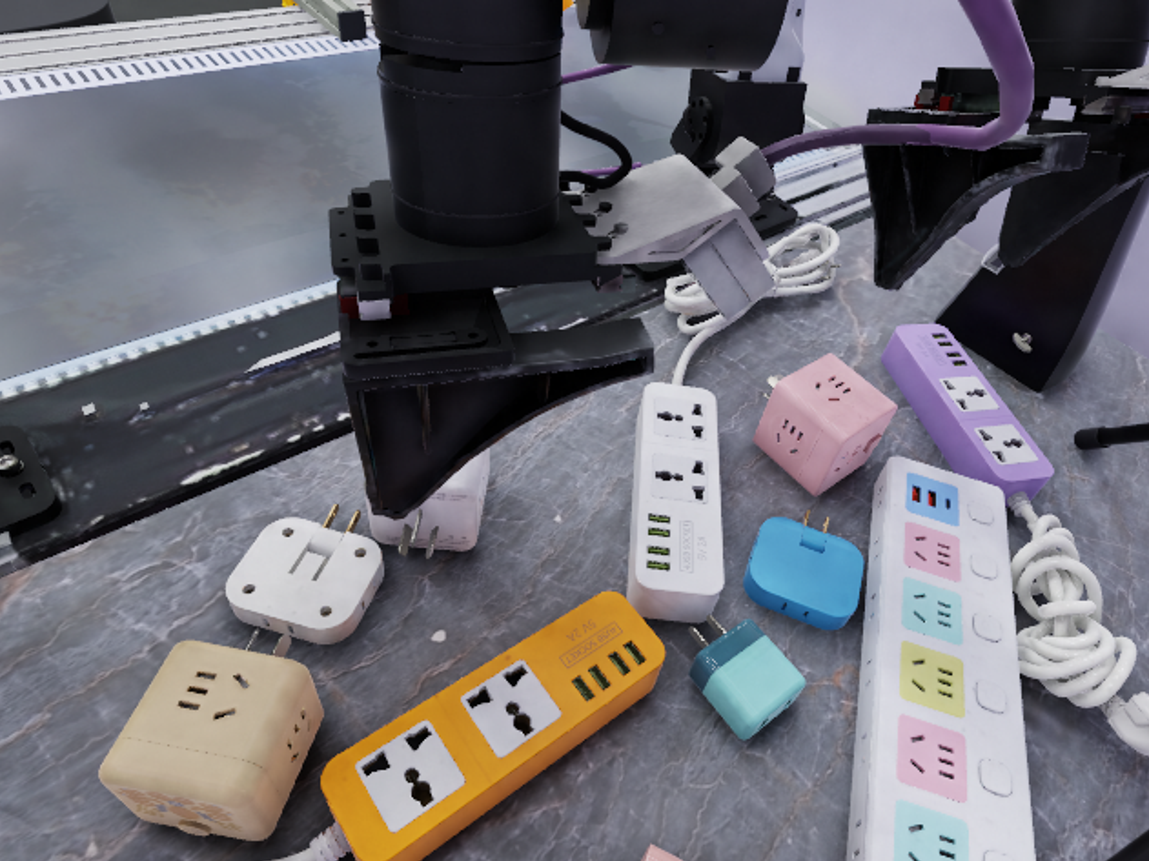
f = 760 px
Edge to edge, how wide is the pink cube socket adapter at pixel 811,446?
Just about 0.088 m.

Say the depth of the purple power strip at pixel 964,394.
That's 0.554 m.

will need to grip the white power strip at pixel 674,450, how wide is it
Around 0.052 m across.

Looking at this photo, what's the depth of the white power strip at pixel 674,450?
Roughly 0.469 m from the viewpoint.

